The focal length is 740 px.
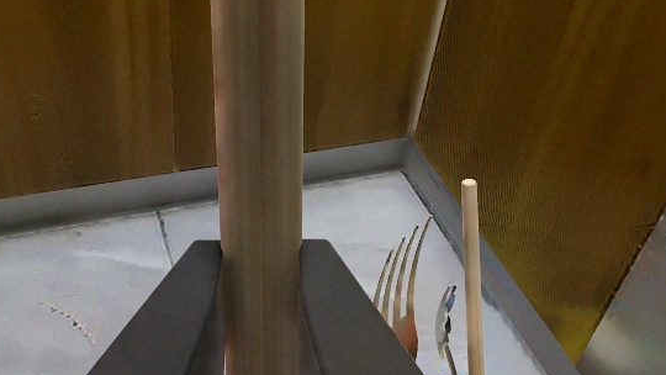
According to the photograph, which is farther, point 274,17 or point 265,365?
point 265,365

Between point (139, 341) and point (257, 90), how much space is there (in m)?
0.03

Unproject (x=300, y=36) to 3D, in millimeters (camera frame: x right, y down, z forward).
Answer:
(-3, -16, 78)

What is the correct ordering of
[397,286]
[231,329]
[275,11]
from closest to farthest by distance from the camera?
[275,11] → [231,329] → [397,286]

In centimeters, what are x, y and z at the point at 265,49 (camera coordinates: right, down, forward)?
(-0.7, -1.5, 7.8)

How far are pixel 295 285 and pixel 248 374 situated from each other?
0.059ft

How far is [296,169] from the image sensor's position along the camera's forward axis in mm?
87

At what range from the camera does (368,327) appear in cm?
8.0

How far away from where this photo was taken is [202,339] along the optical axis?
3.07 inches

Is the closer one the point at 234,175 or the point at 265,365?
the point at 234,175

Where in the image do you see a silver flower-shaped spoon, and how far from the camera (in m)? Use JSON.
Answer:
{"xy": [440, 326], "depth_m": 0.263}

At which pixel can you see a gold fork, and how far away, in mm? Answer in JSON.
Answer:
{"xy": [398, 327], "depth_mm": 246}

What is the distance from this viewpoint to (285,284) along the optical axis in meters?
0.10

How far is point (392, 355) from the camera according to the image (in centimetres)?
7.6

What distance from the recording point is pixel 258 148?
8.5cm

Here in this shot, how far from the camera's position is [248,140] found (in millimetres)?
83

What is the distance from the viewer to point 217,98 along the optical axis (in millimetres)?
81

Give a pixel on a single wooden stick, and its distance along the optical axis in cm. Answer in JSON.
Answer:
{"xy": [472, 216], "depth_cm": 24.1}

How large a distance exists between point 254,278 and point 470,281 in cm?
16.7
